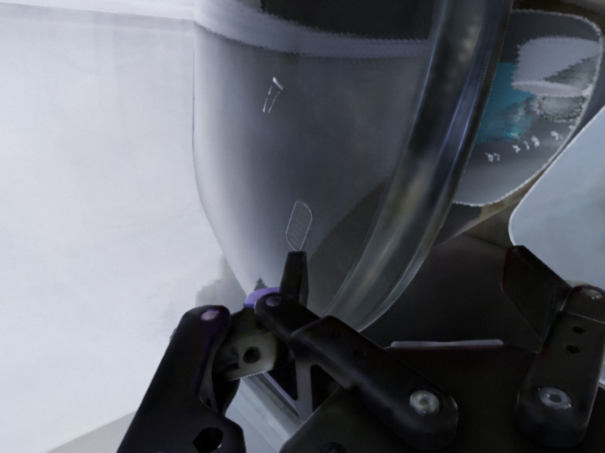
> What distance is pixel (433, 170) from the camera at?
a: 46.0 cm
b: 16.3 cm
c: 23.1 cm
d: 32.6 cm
b
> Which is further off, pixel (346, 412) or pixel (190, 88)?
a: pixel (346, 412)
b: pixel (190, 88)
b
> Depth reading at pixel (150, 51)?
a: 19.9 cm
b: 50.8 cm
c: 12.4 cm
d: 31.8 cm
b
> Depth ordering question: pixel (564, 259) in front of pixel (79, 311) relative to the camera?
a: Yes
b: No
a
